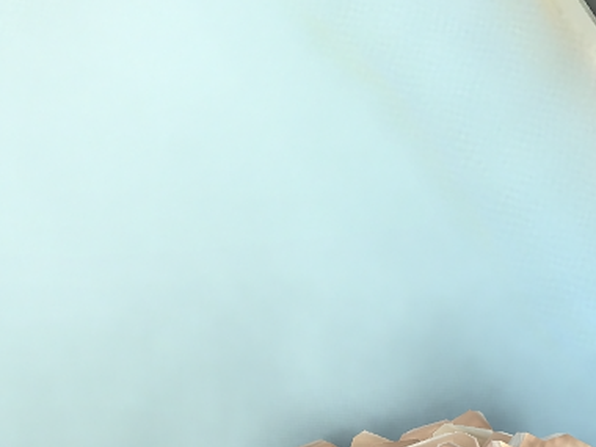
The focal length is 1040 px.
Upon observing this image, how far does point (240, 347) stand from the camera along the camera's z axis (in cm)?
18.9

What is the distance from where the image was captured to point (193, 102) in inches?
7.55

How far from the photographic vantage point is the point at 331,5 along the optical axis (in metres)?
0.19

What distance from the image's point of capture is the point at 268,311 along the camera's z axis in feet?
0.62

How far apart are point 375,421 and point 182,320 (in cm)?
3.9

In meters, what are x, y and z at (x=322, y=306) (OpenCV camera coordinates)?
(0.004, 0.015, 0.190)

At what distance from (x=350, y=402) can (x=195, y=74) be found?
6.6 centimetres

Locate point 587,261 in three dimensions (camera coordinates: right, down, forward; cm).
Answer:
(5.3, 0.7, 19.2)

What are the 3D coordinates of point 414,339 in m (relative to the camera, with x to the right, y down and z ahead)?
(0.021, 0.021, 0.190)

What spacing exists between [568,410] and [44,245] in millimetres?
99

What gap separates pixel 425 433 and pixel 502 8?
0.08 metres

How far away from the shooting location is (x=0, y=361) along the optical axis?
0.614ft

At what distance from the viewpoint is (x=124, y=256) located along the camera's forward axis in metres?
0.19

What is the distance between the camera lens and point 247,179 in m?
0.19

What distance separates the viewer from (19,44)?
191 mm

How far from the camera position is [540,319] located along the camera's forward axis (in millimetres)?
191

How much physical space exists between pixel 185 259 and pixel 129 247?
11 mm

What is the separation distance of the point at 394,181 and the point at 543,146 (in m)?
0.03
